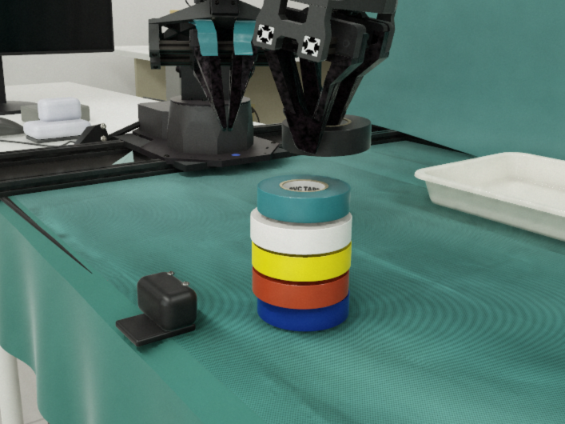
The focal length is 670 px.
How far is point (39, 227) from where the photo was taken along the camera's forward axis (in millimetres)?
736

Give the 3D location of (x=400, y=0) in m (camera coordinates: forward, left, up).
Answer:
(1.220, -0.216, 0.386)

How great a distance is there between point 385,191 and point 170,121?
34.8 cm

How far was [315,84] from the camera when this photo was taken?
0.49 meters

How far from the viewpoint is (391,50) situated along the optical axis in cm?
125.7

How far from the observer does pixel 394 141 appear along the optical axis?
1231 mm

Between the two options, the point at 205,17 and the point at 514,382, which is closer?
the point at 514,382

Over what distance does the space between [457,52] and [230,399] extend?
87.8cm

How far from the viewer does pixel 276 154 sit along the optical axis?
102.9 cm

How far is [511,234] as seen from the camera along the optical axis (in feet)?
2.40

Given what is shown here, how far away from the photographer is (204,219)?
0.77m

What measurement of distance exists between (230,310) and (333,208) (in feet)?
0.42

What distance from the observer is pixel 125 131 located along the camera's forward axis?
1.15 metres

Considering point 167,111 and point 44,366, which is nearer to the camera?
point 44,366

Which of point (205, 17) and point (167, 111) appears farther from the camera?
point (167, 111)

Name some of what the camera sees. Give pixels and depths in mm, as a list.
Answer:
- teal tape (301,199): 473 mm
- white container (525,191): 892 mm

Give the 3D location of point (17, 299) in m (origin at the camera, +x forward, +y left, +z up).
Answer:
(0.791, 0.311, -0.103)

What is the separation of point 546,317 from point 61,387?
0.46 m
